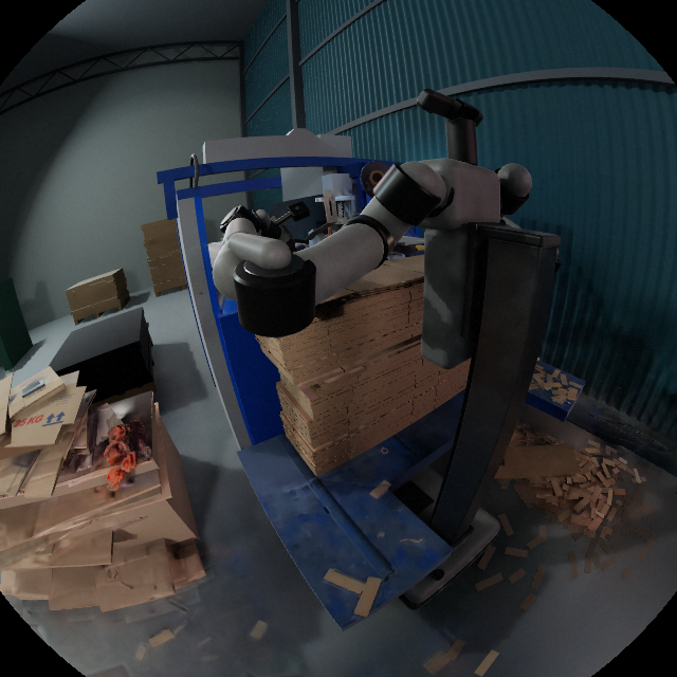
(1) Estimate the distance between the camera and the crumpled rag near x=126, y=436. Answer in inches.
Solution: Approximately 35.2 in.
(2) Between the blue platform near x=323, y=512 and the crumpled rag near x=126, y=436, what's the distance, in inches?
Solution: The distance is about 32.1 in.
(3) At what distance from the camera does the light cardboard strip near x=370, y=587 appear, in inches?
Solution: Maybe 23.4 in.
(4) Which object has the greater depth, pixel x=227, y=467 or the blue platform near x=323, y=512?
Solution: I'd go with pixel x=227, y=467.
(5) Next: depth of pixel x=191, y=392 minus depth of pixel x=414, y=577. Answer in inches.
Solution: Roughly 60.8 in.
